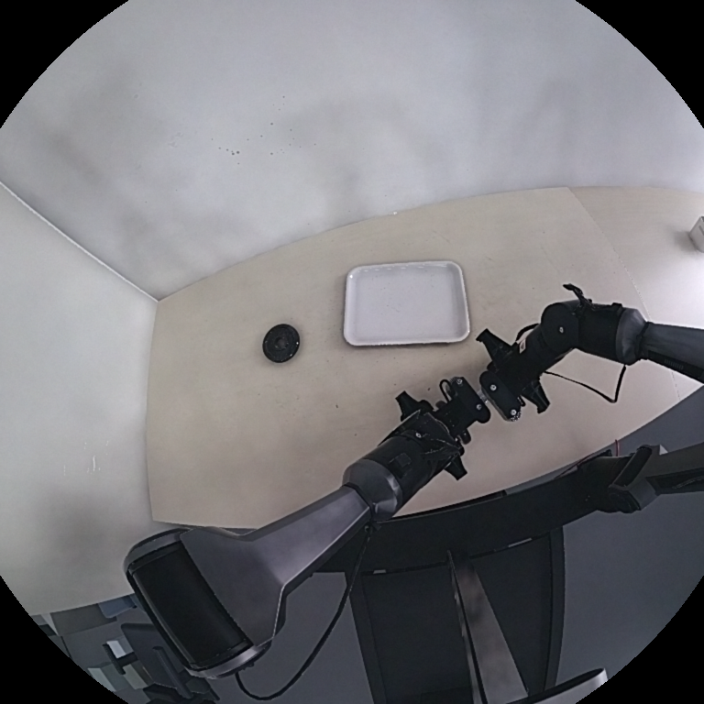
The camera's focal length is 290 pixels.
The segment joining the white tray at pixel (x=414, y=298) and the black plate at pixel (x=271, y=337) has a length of 33.6 centimeters.
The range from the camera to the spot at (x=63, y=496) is 34.3 centimeters.
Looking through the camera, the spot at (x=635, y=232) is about 51.8 centimeters away.
